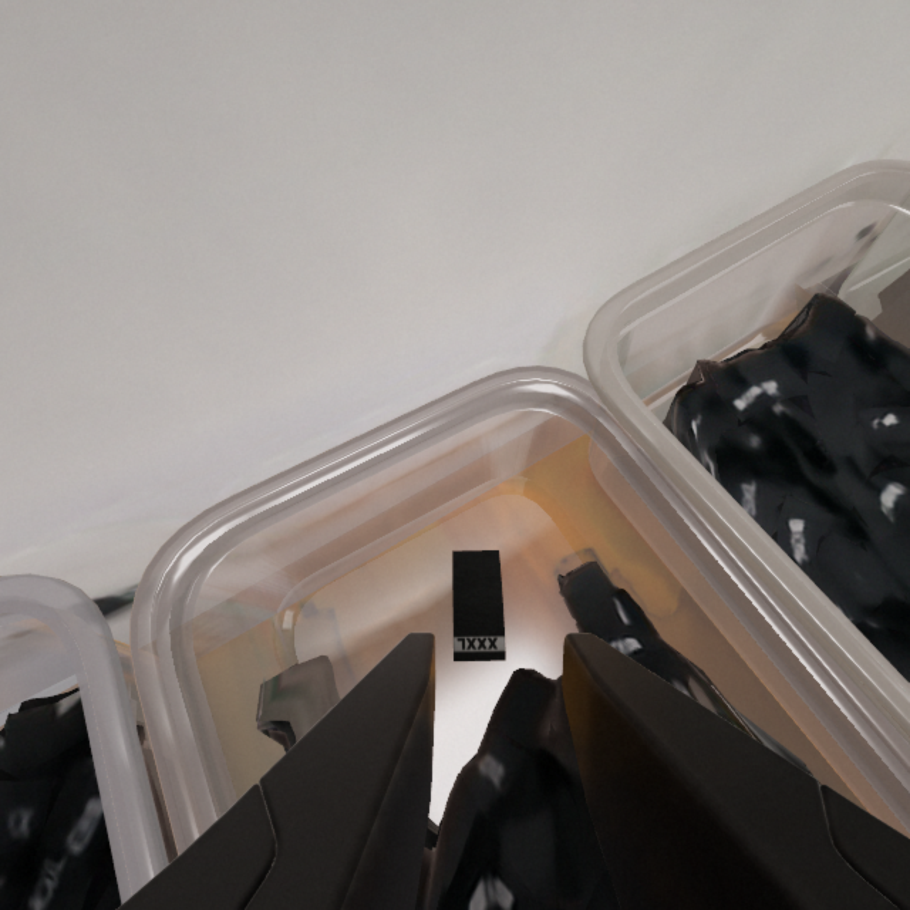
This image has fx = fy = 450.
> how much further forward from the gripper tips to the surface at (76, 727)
1.7 cm forward.
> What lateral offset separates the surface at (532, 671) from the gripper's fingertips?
Probably 1.3 cm to the right.
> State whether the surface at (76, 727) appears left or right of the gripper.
Going by the photo, left.
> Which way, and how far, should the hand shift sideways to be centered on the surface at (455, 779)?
Maybe 0.7 cm to the left.
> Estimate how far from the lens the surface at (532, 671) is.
Close to 11.8 cm.
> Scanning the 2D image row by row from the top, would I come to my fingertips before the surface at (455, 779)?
Yes.
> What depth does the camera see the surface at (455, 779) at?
Maybe 10.8 cm.
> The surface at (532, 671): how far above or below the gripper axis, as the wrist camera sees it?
Move 3.1 cm down.
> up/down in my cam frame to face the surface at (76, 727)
Down from the camera's view.
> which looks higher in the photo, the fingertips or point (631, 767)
In the photo, the fingertips appear higher than point (631, 767).
